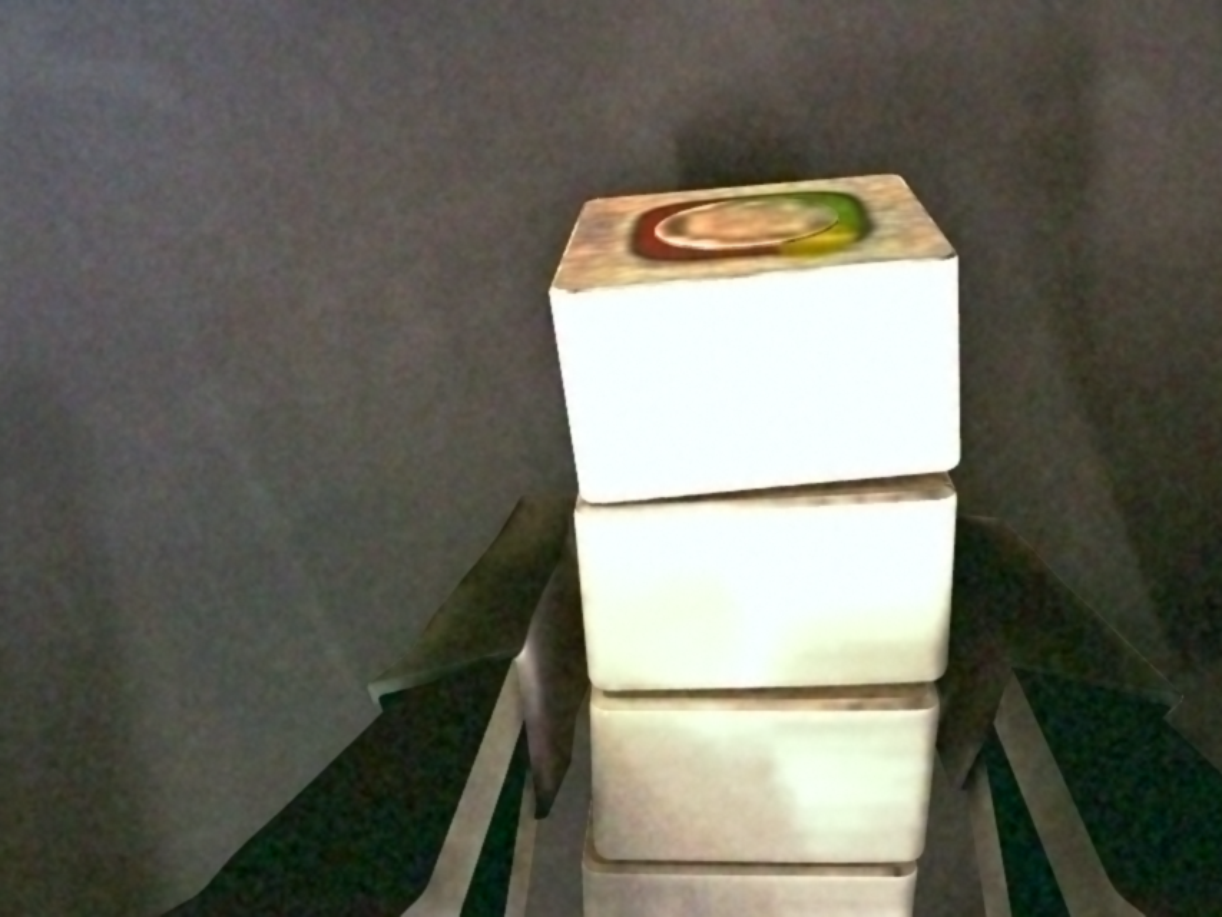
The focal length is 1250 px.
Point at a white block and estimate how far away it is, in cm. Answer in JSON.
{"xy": [785, 387], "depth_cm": 11.4}
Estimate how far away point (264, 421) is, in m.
0.18
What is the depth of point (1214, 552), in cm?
18.7
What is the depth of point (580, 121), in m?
0.16
